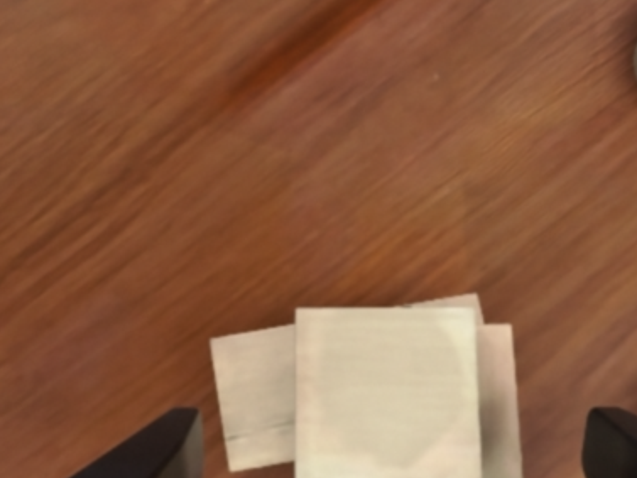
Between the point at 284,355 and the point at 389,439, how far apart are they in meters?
0.050

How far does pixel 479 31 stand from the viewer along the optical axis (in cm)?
22.4

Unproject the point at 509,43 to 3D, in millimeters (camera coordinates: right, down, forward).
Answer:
(57, -58, 224)

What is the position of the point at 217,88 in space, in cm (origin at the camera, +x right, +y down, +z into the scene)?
(-3.0, -4.4, 22.0)

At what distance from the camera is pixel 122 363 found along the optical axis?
0.201 m

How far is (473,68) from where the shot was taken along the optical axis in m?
0.222

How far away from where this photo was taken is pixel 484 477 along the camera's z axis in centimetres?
12.6

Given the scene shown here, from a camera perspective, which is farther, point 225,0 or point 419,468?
point 225,0

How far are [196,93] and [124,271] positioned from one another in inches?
2.24

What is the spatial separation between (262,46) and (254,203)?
0.159 feet

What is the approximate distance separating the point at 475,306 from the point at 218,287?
0.077 metres

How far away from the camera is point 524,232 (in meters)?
0.210

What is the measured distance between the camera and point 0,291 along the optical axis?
0.675 feet

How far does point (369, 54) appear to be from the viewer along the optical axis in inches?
8.77

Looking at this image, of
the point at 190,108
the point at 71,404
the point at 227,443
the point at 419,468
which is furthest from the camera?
the point at 190,108

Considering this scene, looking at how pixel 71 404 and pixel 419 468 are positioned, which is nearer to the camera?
pixel 419 468

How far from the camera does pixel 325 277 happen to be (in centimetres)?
20.7
